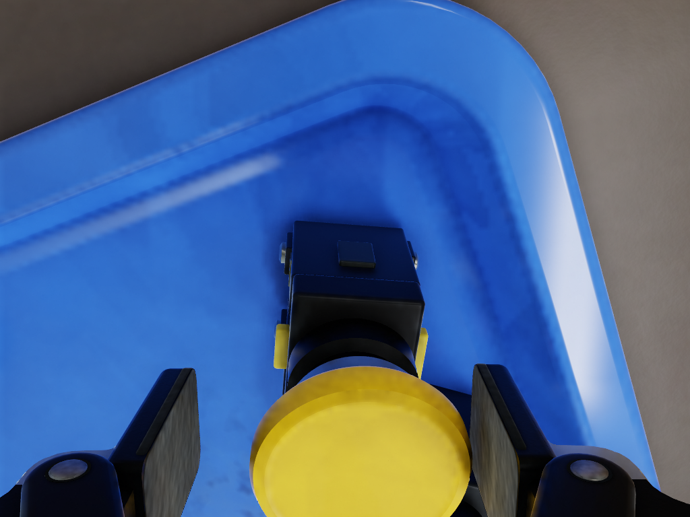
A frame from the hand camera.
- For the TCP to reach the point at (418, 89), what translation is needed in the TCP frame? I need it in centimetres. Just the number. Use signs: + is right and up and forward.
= [1.7, 6.2, 1.8]
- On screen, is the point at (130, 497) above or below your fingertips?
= below
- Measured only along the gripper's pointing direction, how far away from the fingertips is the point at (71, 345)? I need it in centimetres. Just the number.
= 5.7
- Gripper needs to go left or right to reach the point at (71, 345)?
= left
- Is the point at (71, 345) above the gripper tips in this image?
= yes
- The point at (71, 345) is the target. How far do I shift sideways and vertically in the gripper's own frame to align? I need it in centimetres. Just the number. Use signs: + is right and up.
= [-7.7, -1.1]
